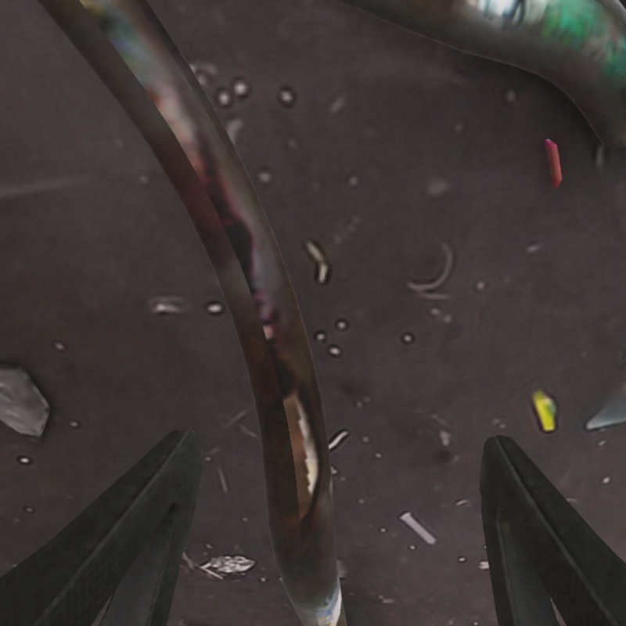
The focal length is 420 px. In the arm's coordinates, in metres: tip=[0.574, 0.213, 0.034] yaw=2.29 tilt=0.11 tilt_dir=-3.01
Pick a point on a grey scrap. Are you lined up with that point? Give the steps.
Grey scrap: at (0, 390)
Going straight down, the gripper lands at: (334, 260)
Offset right in the picture ≈ -0.167 m
Offset up in the picture ≈ -0.073 m
Picture right, in the arm's axes = (cos(yaw), sin(yaw)) = (cos(2.29), sin(2.29)) = (-0.659, 0.752)
Picture up, in the arm's axes = (-sin(yaw), cos(yaw)) = (-0.752, -0.659)
Move = offset right · picture right + offset up · picture up = -0.167 · (-0.659, 0.752) + (-0.073) · (-0.752, -0.659) = (0.165, -0.077) m
Target = tip + move = (0.574, 0.213) + (0.165, -0.077) = (0.739, 0.136) m
Length of the move = √(0.165² + (-0.077)²) = 0.182 m
Lined up (within 0.02 m)? 0.182 ≥ 0.02, so no
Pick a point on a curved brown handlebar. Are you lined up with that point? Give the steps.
Curved brown handlebar: at (203, 187)
Going straight down, the gripper lands at: (334, 260)
Offset right in the picture ≈ -0.035 m
Offset up in the picture ≈ 0.050 m
Picture right, in the arm's axes = (cos(yaw), sin(yaw)) = (cos(2.29), sin(2.29)) = (-0.659, 0.752)
Picture up, in the arm's axes = (-sin(yaw), cos(yaw)) = (-0.752, -0.659)
Move = offset right · picture right + offset up · picture up = -0.035 · (-0.659, 0.752) + 0.050 · (-0.752, -0.659) = (-0.015, -0.059) m
Target = tip + move = (0.574, 0.213) + (-0.015, -0.059) = (0.559, 0.154) m
Length of the move = √((-0.015)² + (-0.059)²) = 0.061 m
Lined up (within 0.02 m)? 0.061 ≥ 0.02, so no
